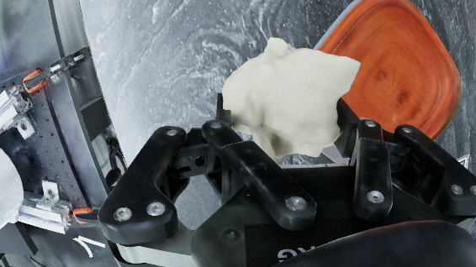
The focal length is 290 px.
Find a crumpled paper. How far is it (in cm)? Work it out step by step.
Position in the image: (287, 86)
Edge pixels: (222, 85), (337, 117)
Apparent size = sqrt((337 - 222)^2 + (117 - 85)^2) = 119 px
True size: about 6.2 cm
Depth = focal length * true size / apparent size = 290 * 6.2 / 119 = 15.1 cm
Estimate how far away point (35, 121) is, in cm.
41.6
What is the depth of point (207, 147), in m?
0.120
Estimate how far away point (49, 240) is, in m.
0.501
